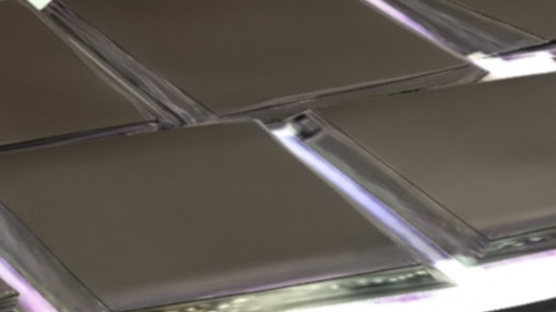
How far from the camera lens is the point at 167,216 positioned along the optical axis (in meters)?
2.064

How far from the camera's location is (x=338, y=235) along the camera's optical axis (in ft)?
6.723

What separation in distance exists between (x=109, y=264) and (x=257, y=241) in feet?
0.300

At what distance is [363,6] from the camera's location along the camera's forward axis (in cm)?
240.2

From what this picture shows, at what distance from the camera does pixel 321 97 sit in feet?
7.397

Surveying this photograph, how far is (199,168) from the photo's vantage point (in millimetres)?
2130

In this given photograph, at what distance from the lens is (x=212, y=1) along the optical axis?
238.7 centimetres

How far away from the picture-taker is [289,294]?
1.982 meters

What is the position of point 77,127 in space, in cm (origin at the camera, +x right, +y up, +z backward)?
(-12.2, 1.7, -217.8)

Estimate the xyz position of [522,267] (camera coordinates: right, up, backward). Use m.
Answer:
(0.140, -0.064, -2.044)

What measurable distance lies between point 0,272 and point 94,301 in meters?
0.070

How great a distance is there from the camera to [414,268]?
2013 mm

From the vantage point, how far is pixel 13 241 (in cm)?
203.3

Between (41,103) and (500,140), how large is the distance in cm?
28.4

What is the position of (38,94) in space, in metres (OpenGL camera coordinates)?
(-0.148, 0.038, -2.218)
